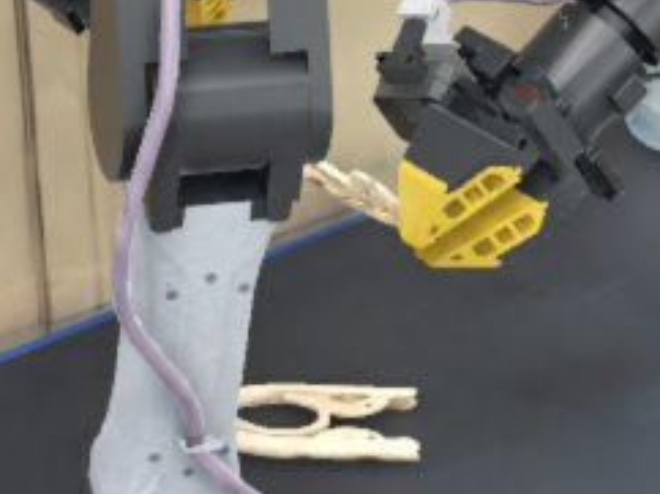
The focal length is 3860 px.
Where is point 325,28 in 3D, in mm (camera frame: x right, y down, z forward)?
(-2, -90, 1596)

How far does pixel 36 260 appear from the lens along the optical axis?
88.39 inches

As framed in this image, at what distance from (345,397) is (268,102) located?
604mm

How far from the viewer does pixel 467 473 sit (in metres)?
2.104

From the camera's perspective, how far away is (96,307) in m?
2.276

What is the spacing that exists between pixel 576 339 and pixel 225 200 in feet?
2.188

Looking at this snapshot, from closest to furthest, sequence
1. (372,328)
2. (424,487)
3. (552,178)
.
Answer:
(552,178) → (424,487) → (372,328)

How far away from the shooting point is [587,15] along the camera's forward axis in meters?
1.914

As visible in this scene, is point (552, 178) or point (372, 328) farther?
point (372, 328)

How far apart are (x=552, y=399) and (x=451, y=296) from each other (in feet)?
0.468

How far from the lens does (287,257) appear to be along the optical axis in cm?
234.9

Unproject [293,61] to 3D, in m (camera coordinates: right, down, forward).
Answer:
(-0.015, -0.077, 1.598)

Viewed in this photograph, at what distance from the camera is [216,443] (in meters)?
1.697

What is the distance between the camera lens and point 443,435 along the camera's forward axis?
2.144m

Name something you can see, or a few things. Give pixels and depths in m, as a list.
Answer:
- beige folding hanger (257,443): 2.111 m

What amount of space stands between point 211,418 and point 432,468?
426 mm

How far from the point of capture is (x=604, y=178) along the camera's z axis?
1933mm

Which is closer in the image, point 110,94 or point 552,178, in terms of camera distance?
point 110,94
